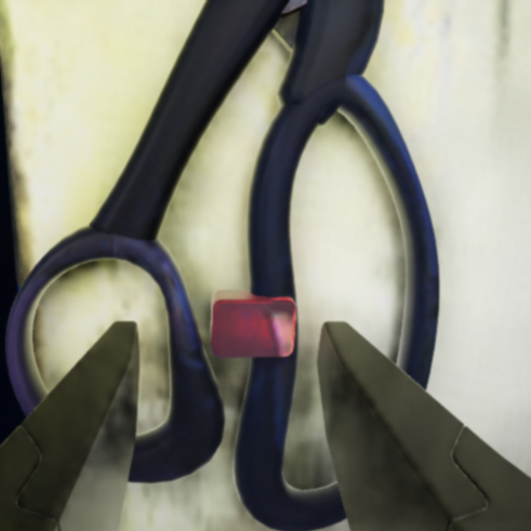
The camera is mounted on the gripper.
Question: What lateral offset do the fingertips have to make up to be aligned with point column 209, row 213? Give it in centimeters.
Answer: Left 0.4 cm

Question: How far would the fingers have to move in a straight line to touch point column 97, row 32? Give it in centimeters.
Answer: 6.1 cm

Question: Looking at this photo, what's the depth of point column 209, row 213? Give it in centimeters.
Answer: 12.6 cm

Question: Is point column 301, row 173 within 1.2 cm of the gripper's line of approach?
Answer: No

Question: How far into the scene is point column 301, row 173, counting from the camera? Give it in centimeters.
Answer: 12.5 cm

